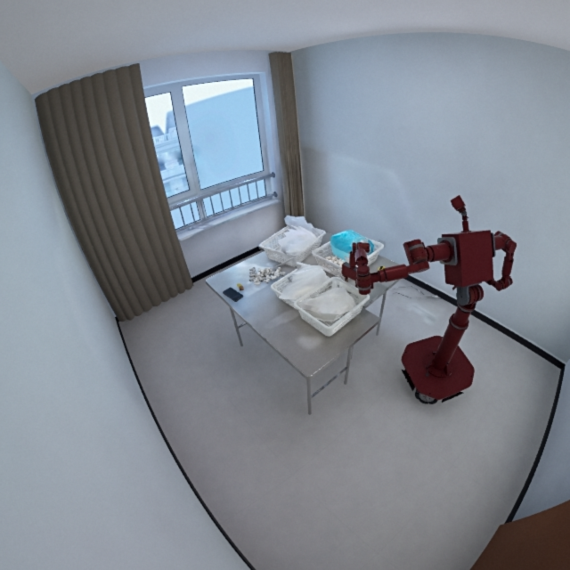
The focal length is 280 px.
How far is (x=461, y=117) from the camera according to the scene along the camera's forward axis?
173.5cm

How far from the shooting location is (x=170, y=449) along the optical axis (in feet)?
5.468

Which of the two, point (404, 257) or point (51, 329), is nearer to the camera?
point (51, 329)

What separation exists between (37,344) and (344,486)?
5.992 feet

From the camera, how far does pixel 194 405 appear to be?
204.3cm

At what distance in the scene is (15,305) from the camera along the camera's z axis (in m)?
0.568

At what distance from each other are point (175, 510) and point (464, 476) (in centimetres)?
181.3

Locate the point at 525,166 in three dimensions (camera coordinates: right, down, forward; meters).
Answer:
(1.930, -0.953, 1.487)

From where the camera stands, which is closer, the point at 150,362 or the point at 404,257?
the point at 150,362

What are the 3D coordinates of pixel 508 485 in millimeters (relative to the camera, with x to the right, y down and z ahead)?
(1583, 1425, 1139)

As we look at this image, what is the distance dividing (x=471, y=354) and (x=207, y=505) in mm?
2514

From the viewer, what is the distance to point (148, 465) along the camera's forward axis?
1020mm

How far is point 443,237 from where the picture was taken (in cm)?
144.3

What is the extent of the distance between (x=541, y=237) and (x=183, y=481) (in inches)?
129.00

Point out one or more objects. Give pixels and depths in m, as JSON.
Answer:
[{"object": "white basket", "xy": [308, 315], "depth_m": 1.547}, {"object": "blue plastic sack", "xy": [344, 238], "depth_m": 2.047}, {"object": "bags", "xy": [332, 303], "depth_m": 1.610}]

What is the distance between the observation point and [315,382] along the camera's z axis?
2.158 m

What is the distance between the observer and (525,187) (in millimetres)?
1575

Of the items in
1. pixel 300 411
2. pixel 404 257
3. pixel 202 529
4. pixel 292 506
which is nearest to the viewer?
pixel 202 529
